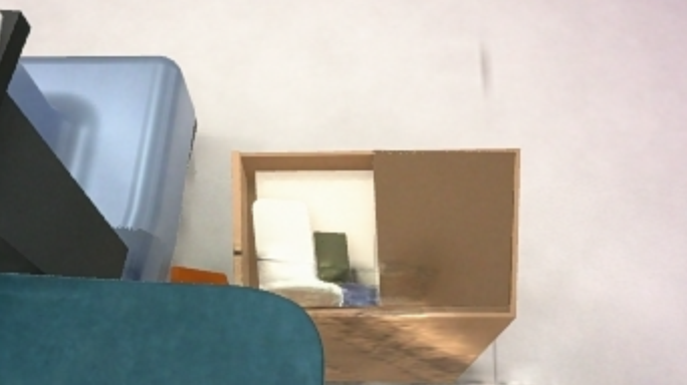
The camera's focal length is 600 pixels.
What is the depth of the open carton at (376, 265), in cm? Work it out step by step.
Real span ≈ 38.9 cm
Opposite edges: (233, 265), (517, 265)
Apparent span = 517 − 233 = 284 px
Distance = focal length × real span / apparent span = 600 × 38.9 / 284 = 82.2 cm
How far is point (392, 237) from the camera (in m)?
0.844
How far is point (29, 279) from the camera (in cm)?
53.7
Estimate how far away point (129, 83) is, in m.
1.189
